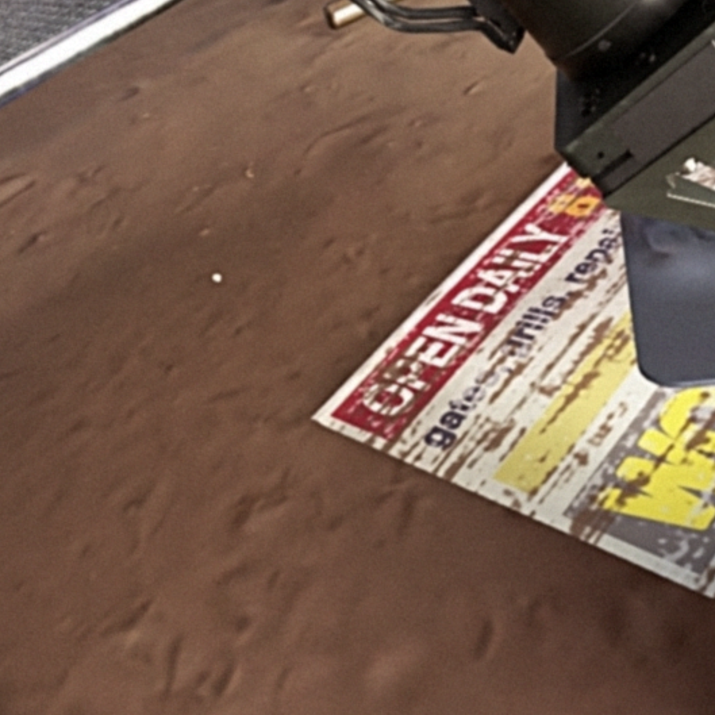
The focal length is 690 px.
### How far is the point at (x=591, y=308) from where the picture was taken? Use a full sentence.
Along the camera's viewing axis, the point at (x=591, y=308) is 51.0 centimeters out.

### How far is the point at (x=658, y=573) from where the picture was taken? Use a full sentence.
Along the camera's viewing axis, the point at (x=658, y=573) is 33.9 centimeters out.

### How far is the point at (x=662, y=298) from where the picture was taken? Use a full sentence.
Along the camera's viewing axis, the point at (x=662, y=298) is 25.5 centimeters out.

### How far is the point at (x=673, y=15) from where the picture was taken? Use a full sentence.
Along the camera's viewing axis, the point at (x=673, y=15) is 21.6 centimeters out.

